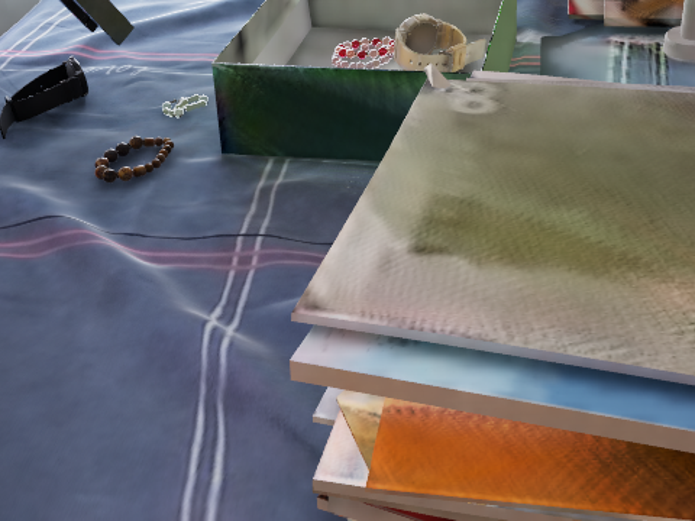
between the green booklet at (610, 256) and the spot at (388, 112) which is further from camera the spot at (388, 112)
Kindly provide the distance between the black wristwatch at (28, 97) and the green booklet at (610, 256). 0.593 m
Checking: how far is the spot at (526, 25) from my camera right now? 1.059 m
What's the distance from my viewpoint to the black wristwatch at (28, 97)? 0.924 m
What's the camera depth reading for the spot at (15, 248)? 0.758 m
